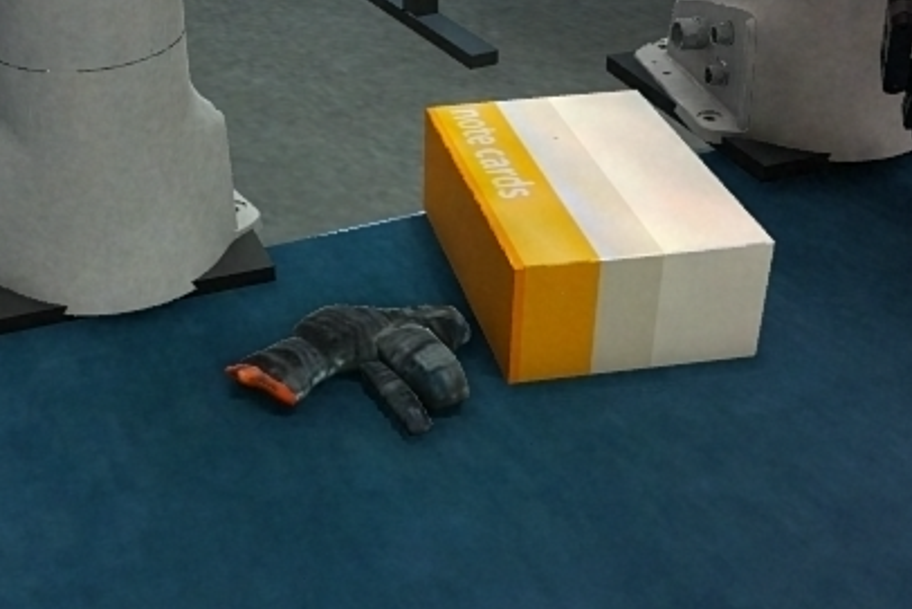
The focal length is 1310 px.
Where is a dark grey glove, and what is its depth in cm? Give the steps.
Pixel: (382, 340)
Edges: (224, 370), (462, 370)
Size in the image = 462 − 224 = 238 px
True size ≈ 12.0 cm
Depth = focal length × true size ÷ size in the image = 1310 × 12.0 ÷ 238 = 66.1 cm
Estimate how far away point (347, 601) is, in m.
0.545
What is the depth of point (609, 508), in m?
0.588
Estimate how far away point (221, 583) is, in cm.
55.6
